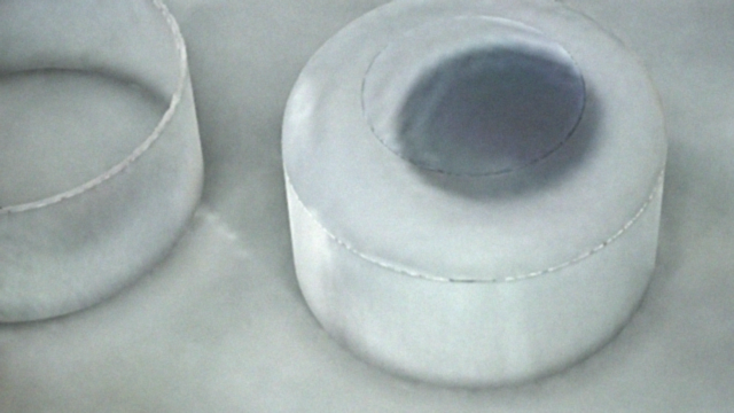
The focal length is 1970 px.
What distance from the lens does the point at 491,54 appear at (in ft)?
2.379

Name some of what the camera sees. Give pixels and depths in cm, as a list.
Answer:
- white round container (420, 340): 71.3 cm

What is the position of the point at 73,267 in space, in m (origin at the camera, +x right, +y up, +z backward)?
(-0.111, -0.023, -0.745)

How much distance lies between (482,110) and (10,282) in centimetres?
19.0

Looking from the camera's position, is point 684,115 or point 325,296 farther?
point 684,115

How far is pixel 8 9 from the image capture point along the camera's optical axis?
82.6 centimetres

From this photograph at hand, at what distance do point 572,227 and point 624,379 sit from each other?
79mm

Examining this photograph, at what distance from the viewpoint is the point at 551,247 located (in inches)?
26.74

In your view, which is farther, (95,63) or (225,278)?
(95,63)

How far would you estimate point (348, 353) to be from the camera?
743 mm

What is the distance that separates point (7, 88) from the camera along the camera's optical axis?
2.774 ft

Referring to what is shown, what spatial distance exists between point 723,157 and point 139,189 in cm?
23.9

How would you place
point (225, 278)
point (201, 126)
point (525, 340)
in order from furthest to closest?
point (201, 126), point (225, 278), point (525, 340)

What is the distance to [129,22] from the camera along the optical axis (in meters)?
0.813

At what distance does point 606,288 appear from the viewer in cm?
71.2

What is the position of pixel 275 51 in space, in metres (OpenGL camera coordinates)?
(-0.040, 0.067, -0.854)

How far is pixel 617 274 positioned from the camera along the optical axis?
28.03 inches
